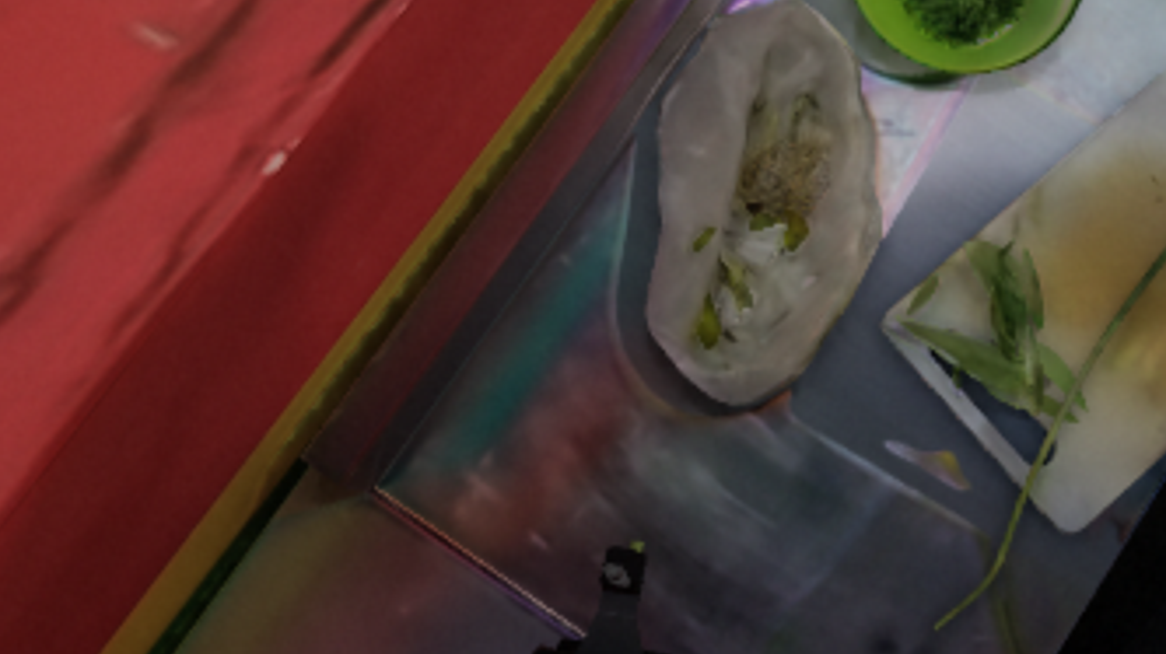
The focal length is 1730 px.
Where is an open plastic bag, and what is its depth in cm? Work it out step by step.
Pixel: (726, 267)
Edges: (658, 193), (881, 206)
Apparent size = √((881 − 658)² + (206 − 193)²) = 223 px
Real size ≈ 17.0 cm
Distance from the camera = focal length × real size ÷ apparent size = 1730 × 17.0 ÷ 223 = 131.9 cm
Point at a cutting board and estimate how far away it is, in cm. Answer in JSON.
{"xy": [1118, 187], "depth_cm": 130.4}
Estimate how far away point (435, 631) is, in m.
1.24
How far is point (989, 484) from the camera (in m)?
1.26
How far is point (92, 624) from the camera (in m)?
1.07
